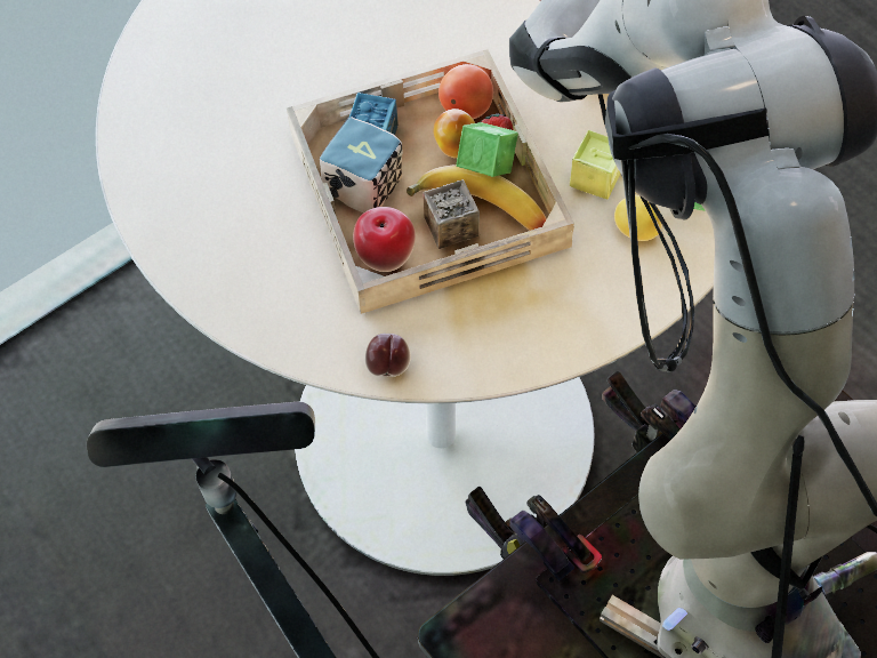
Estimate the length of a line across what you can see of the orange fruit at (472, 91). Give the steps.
True size ≈ 7.1 cm
Endpoints: (440, 82), (493, 97)
Apparent size = √((493 - 440)² + (97 - 82)²) = 55 px
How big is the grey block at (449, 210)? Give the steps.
True size ≈ 7.5 cm
Endpoints: (442, 186), (460, 242)
Apparent size = √((460 - 442)² + (242 - 186)²) = 59 px
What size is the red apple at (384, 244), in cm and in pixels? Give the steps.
True size ≈ 7.9 cm
Endpoints: (384, 207), (384, 271)
Apparent size = 271 - 207 = 64 px
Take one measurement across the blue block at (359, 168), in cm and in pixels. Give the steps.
True size ≈ 10.6 cm
Endpoints: (340, 199), (384, 130)
Apparent size = √((384 - 340)² + (199 - 130)²) = 82 px
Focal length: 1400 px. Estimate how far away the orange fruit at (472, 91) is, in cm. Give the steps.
Distance from the camera = focal length × true size / apparent size = 1400 × 7.1 / 55 = 180.7 cm
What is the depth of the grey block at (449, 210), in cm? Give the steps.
Distance from the camera = focal length × true size / apparent size = 1400 × 7.5 / 59 = 178.0 cm
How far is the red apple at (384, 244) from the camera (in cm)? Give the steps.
Distance from the camera = focal length × true size / apparent size = 1400 × 7.9 / 64 = 172.8 cm
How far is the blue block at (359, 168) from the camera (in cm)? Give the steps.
Distance from the camera = focal length × true size / apparent size = 1400 × 10.6 / 82 = 181.0 cm
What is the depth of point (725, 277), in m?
1.101
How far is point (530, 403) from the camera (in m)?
2.828
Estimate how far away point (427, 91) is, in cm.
188.4
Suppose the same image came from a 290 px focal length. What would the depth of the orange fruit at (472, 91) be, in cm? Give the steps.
Distance from the camera = focal length × true size / apparent size = 290 × 7.1 / 55 = 37.4 cm
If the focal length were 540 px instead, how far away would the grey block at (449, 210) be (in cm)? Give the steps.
Distance from the camera = focal length × true size / apparent size = 540 × 7.5 / 59 = 68.6 cm
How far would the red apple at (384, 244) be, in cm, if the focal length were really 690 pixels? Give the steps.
Distance from the camera = focal length × true size / apparent size = 690 × 7.9 / 64 = 85.2 cm
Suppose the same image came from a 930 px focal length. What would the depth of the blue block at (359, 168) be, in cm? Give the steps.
Distance from the camera = focal length × true size / apparent size = 930 × 10.6 / 82 = 120.2 cm
